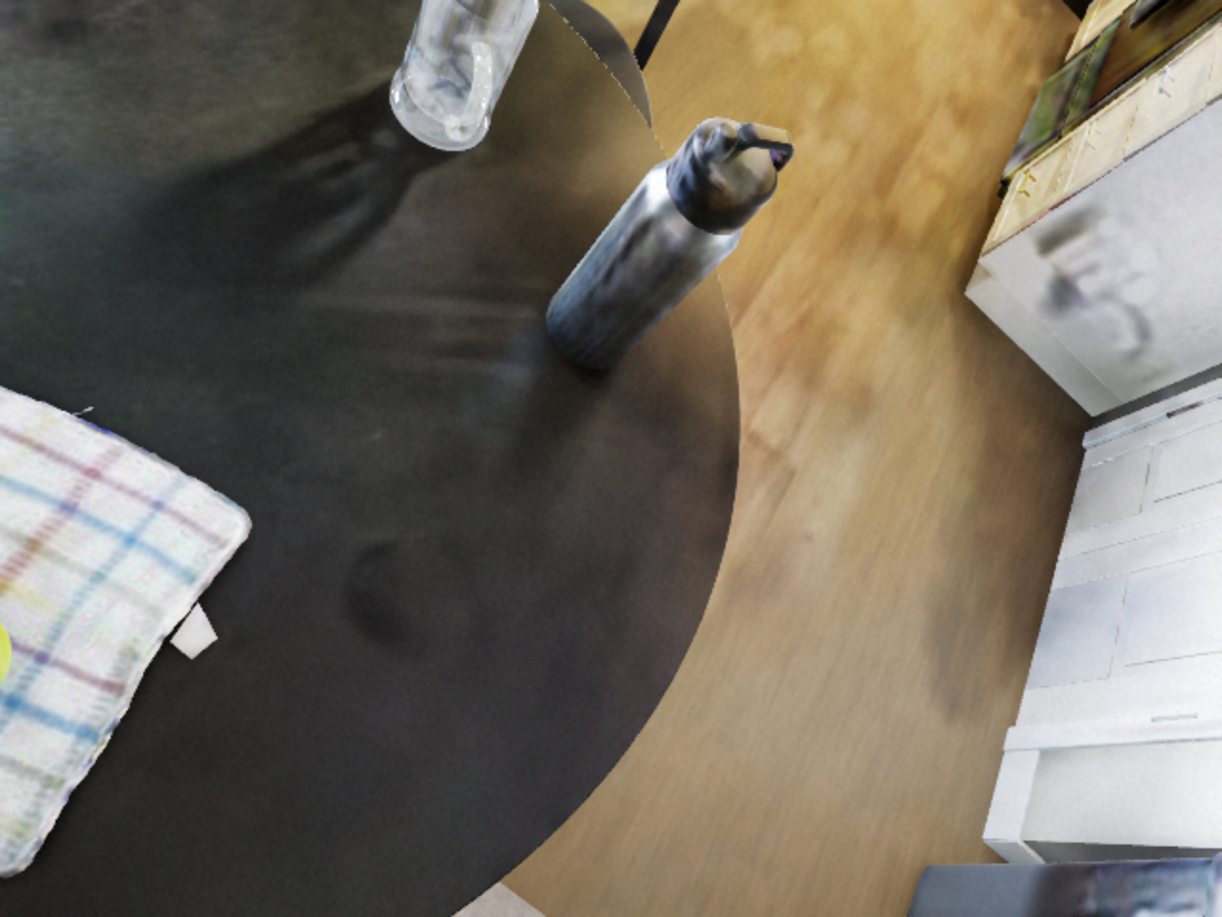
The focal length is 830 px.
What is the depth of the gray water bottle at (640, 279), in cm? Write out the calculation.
Physical span ≈ 8.3 cm
Edge pixels: (599, 238), (671, 311)
Apparent span = √((671 - 599)² + (311 - 238)²) = 103 px
Distance from the camera = focal length × physical span / apparent span = 830 × 8.3 / 103 = 66.9 cm
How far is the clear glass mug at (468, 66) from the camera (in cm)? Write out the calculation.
Physical span ≈ 8.7 cm
Edge pixels: (408, 44), (505, 81)
Apparent span = √((505 - 408)² + (81 - 44)²) = 104 px
Distance from the camera = focal length × physical span / apparent span = 830 × 8.7 / 104 = 69.4 cm
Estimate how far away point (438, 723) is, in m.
0.608
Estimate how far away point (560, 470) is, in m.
0.727
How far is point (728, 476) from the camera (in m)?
0.809
